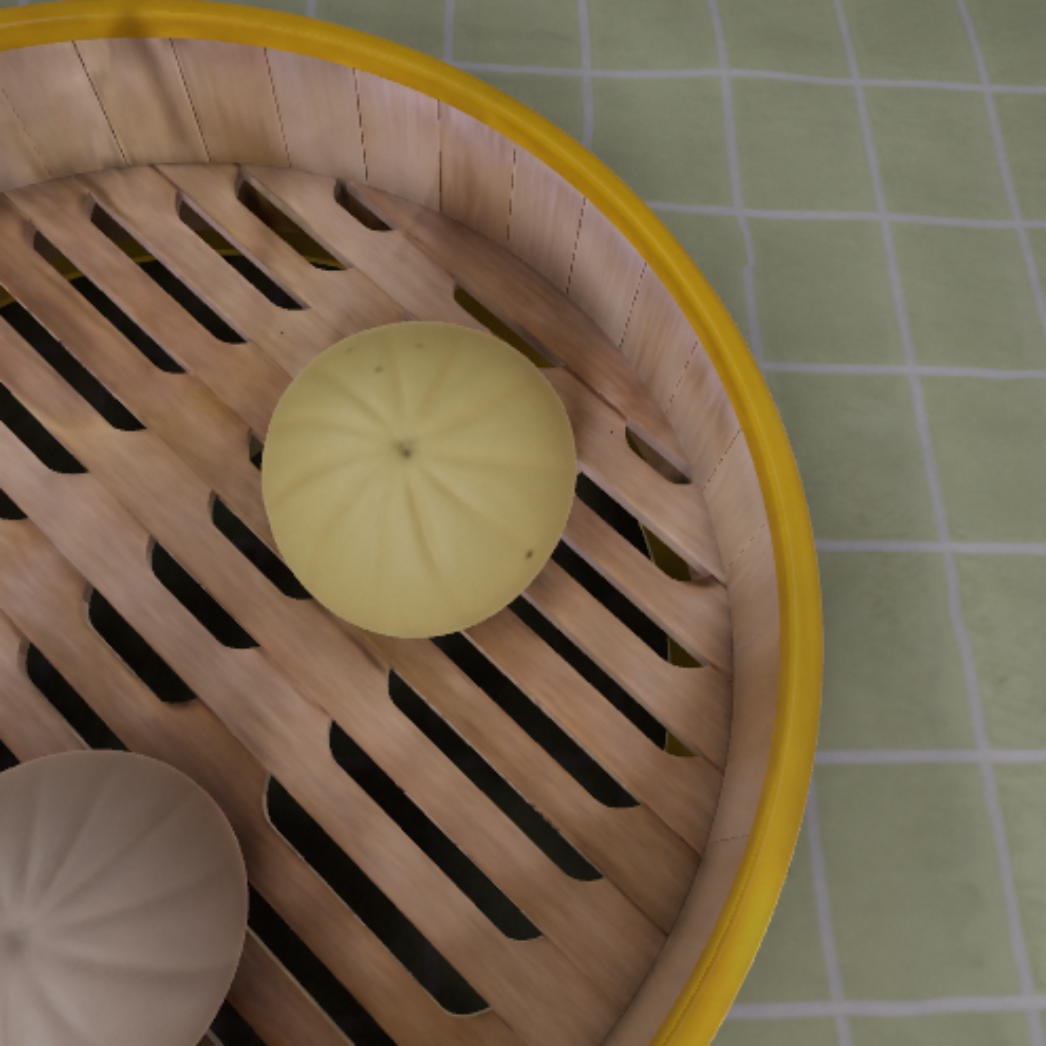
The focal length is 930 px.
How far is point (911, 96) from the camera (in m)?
0.27
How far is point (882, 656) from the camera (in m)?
0.20
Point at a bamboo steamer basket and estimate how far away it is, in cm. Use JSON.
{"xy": [157, 138], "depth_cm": 20.2}
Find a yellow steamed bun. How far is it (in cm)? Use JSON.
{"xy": [402, 470], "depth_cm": 14.4}
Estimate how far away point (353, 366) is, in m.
0.15
